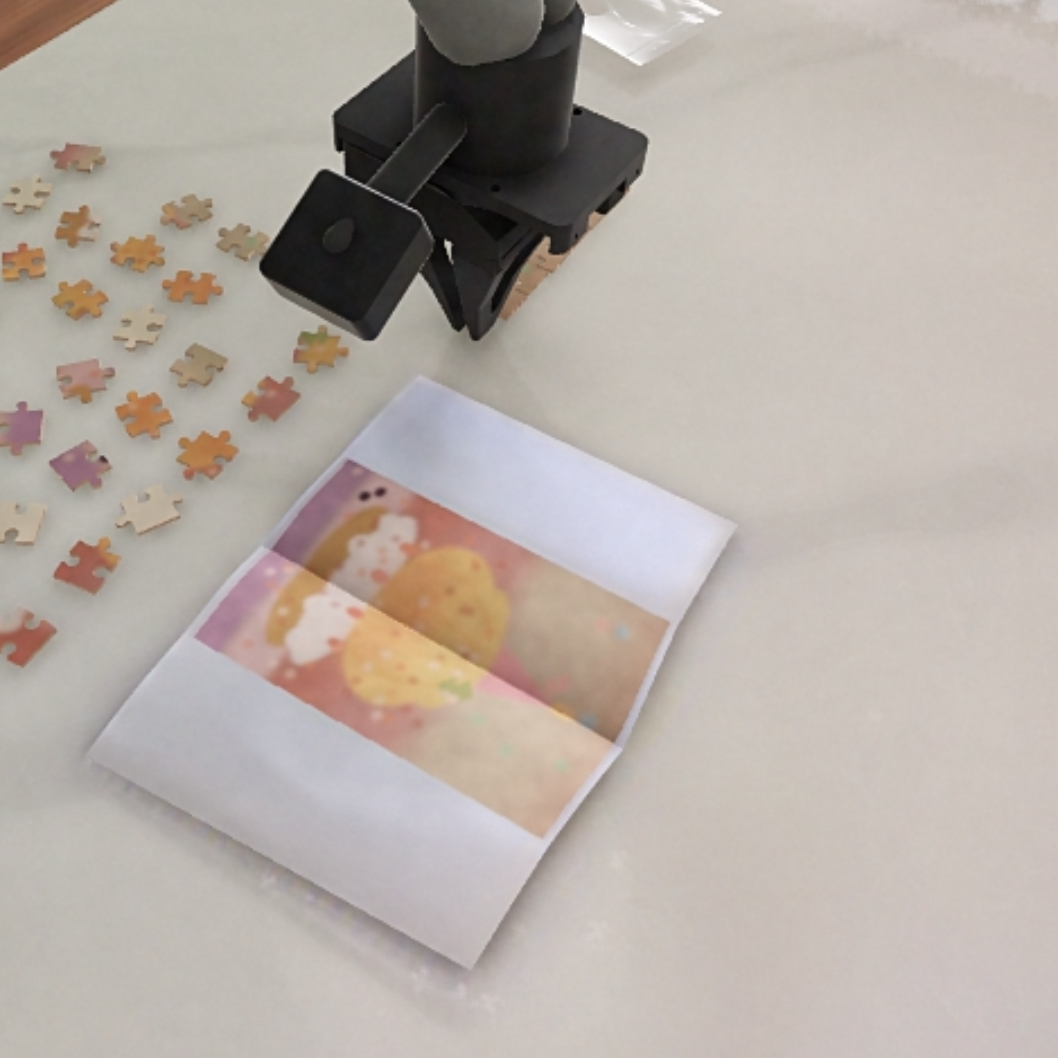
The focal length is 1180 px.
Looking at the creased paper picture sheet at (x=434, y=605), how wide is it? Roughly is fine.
~6 inches
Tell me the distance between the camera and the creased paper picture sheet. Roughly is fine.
~17 inches
